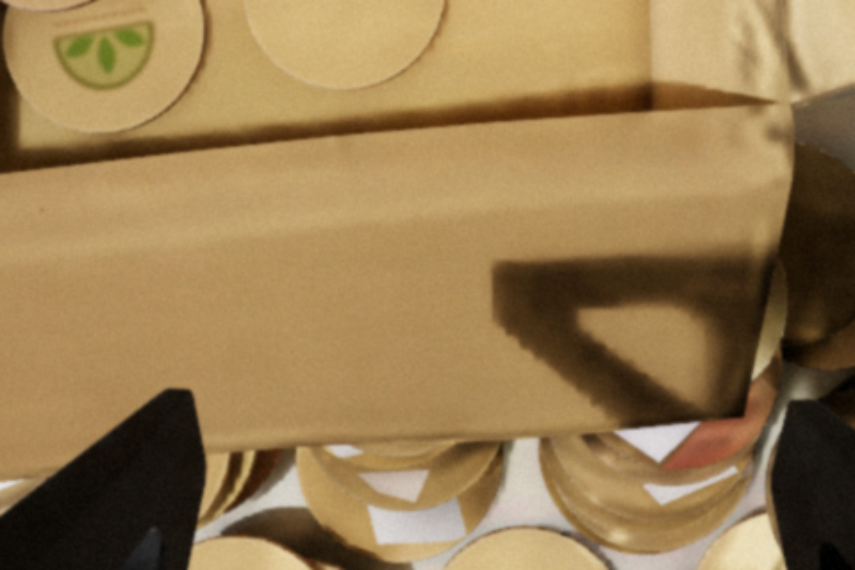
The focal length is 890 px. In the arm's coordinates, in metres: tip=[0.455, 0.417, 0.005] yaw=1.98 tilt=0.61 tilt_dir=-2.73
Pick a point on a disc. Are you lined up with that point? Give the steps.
Disc: pixel (438, 490)
Spot straight below the gripper: (483, 366)
Gap right in the image ≈ -0.010 m
Gap up in the image ≈ -0.041 m
Image right, in the arm's axes = (cos(yaw), sin(yaw)) = (cos(1.98), sin(1.98)) = (-0.398, 0.917)
Image up, in the arm's axes = (-sin(yaw), cos(yaw)) = (-0.917, -0.398)
Move = gap right · image right + gap up · image up = -0.010 · (-0.398, 0.917) + (-0.041) · (-0.917, -0.398) = (0.042, 0.007) m
Goal = tip + move = (0.455, 0.417) + (0.042, 0.007) = (0.497, 0.424) m
Distance to move = √(0.042² + 0.007²) = 0.043 m
Lined up (within 0.02 m)? 0.043 ≥ 0.02, so no
